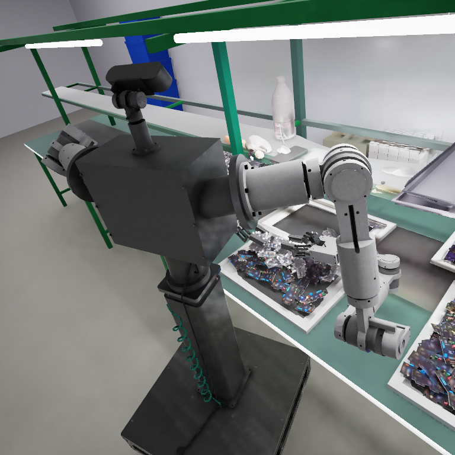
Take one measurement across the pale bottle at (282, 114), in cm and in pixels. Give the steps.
Physical size ~ 8.4 cm
Endpoints: (272, 116), (293, 114)
Size in pixels = sqrt((293 - 272)**2 + (116 - 114)**2) = 21 px
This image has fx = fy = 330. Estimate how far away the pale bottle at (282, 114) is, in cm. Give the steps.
Depth = focal length * physical size / size in pixels = 330 * 8.4 / 21 = 132.0 cm
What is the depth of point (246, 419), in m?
1.253
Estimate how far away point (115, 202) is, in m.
0.820
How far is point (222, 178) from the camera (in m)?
0.719
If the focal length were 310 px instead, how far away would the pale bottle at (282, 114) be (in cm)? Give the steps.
Depth = focal length * physical size / size in pixels = 310 * 8.4 / 21 = 124.0 cm
